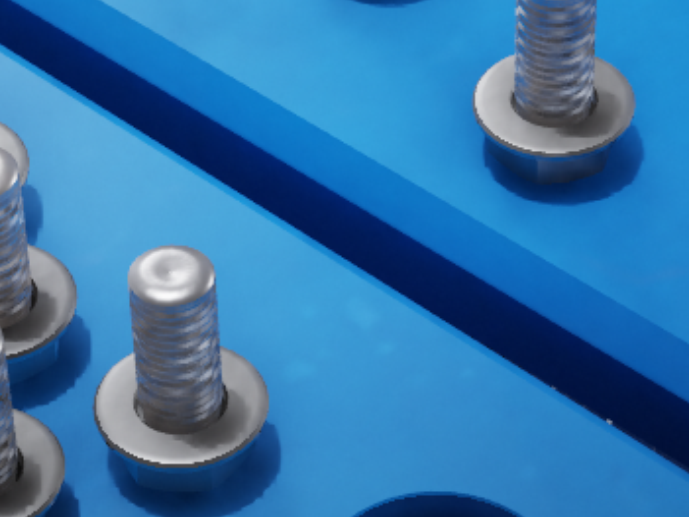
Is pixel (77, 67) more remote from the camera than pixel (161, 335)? Yes.
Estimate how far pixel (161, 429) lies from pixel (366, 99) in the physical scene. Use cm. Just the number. 11.2
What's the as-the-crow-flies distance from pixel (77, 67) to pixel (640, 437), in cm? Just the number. 15.6
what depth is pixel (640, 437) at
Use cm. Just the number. 73.0
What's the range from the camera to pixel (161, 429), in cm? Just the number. 68.4
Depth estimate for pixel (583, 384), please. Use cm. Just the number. 73.3
